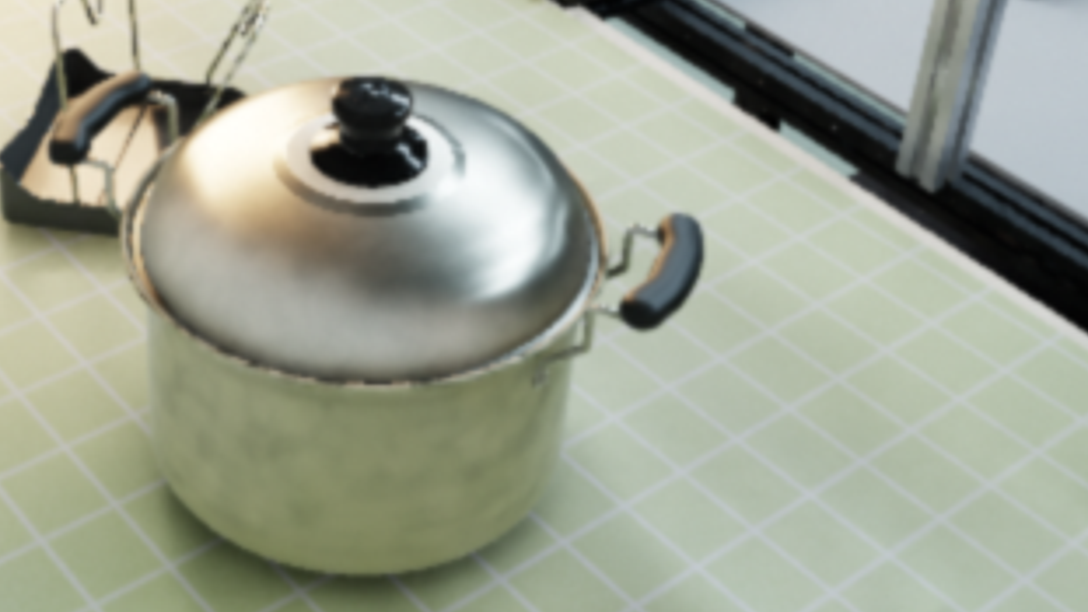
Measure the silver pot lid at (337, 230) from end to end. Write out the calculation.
Real span: about 20.8 cm
Endpoints: (132, 230), (593, 230)
Span in pixels = 593 - 132 = 461 px
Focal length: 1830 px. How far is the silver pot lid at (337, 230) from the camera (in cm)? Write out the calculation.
Depth = focal length * real span / span in pixels = 1830 * 20.8 / 461 = 82.6 cm
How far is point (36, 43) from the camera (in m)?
1.218
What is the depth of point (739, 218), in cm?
108.1
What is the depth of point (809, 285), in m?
1.029
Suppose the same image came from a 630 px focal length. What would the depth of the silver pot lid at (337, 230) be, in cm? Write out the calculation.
Depth = focal length * real span / span in pixels = 630 * 20.8 / 461 = 28.4 cm
